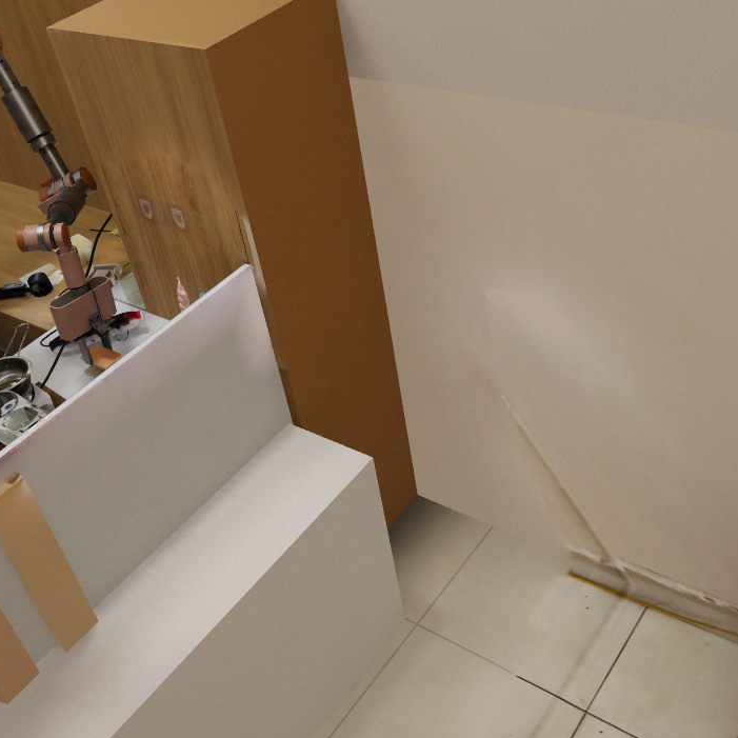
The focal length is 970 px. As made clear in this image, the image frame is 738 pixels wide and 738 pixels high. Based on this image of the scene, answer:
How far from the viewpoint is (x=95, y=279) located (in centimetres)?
209.9

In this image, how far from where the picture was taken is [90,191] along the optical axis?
2254 mm

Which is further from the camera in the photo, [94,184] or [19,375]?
[94,184]

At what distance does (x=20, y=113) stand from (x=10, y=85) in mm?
66

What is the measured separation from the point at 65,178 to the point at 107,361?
463 millimetres

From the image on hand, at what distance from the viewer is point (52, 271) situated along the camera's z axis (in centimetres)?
257.2

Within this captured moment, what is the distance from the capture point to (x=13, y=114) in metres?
2.21

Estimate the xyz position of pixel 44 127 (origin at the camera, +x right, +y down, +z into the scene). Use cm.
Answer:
(-75.0, -55.6, 222.3)

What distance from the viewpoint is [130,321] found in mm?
2242

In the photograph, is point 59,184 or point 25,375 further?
point 59,184

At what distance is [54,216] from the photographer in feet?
6.71

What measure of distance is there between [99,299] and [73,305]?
6.9 centimetres

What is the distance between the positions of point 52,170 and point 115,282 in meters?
0.34

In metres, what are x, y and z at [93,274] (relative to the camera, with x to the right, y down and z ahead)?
(-0.721, -0.247, 2.512)

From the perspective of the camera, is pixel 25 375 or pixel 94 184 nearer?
pixel 25 375

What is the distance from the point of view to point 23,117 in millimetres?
2205

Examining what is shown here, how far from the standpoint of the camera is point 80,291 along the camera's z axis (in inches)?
80.36
